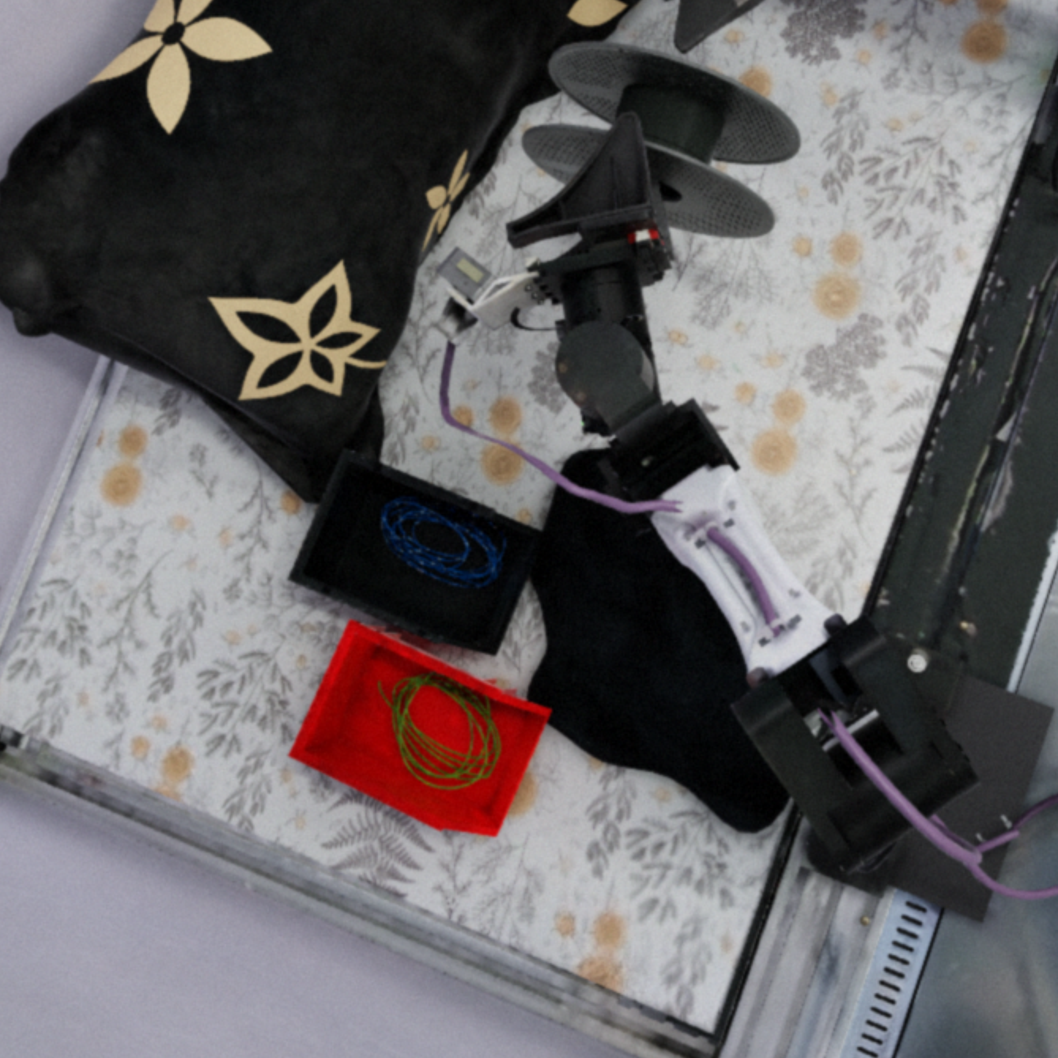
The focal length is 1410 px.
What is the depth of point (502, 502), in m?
1.243
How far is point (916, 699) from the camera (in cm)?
76.0
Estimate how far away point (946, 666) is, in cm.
116.0
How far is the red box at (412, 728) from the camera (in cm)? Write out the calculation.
Real size ≈ 18.5 cm
Edges: (319, 685), (521, 780)
Apparent size = sqrt((521 - 319)^2 + (780 - 685)^2) = 223 px
Depth = focal length * real size / apparent size = 1410 * 18.5 / 223 = 117.0 cm
